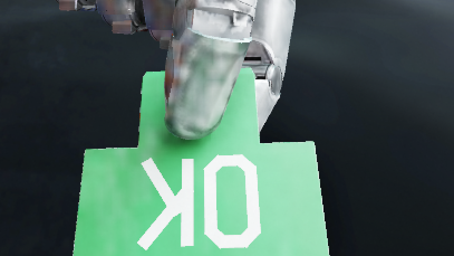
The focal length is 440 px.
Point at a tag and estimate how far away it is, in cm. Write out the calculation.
Position in the image: (220, 217)
Endpoints: (77, 222), (324, 218)
Size in the image = √((324 - 77)² + (222 - 218)²) = 247 px
Real size ≈ 6.4 cm
Depth = focal length × real size / size in the image = 440 × 6.4 / 247 = 11.4 cm
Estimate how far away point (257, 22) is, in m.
0.17
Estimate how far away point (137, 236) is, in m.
0.11
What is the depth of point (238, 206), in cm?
11.4
